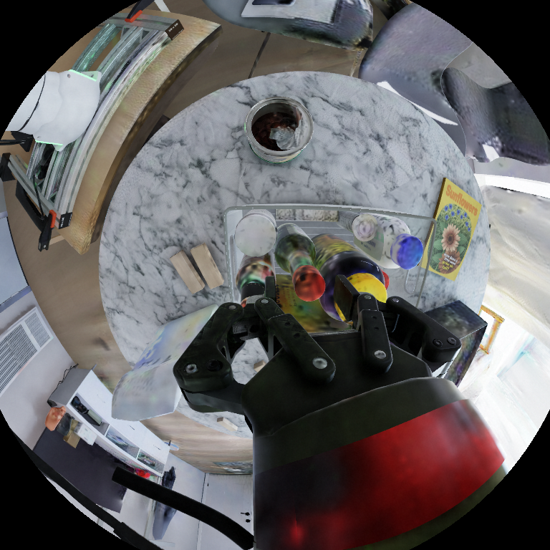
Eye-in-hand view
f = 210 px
nearer of the spot at pixel 278,323 and the can at 270,128: The spot at pixel 278,323.
greater camera distance (the spot at pixel 381,126, the spot at pixel 456,305): The spot at pixel 456,305.
the spot at pixel 283,132 / the can at 270,128 distance: 24 millimetres.
the spot at pixel 286,144 depth: 240 millimetres.
